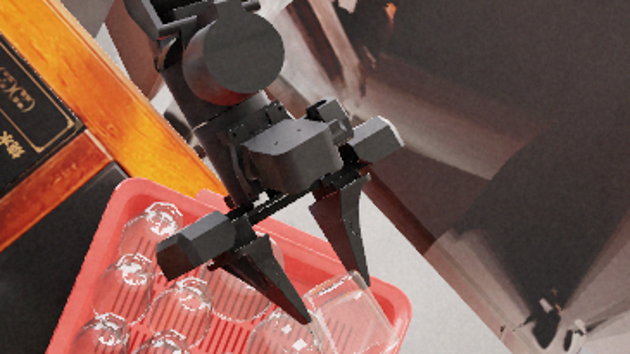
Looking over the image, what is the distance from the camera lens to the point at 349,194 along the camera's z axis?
3.65 meters

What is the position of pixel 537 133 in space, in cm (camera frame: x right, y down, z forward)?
(18.3, -3.5, 431.9)

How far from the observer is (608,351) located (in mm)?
4271

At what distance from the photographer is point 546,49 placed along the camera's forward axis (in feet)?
14.25

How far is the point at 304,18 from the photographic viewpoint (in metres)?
4.31

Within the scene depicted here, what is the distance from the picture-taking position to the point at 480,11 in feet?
14.24

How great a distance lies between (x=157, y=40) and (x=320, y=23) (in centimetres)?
69.7

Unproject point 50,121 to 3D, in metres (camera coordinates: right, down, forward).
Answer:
(-0.197, -0.041, 3.913)

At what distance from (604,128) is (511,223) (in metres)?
0.12

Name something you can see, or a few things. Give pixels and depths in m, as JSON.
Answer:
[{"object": "glass", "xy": [361, 339], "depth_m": 3.632}]

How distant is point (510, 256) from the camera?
427.9 centimetres

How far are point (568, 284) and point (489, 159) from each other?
4.79 inches

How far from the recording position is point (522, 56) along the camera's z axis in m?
4.34

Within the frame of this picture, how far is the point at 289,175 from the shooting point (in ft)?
11.74
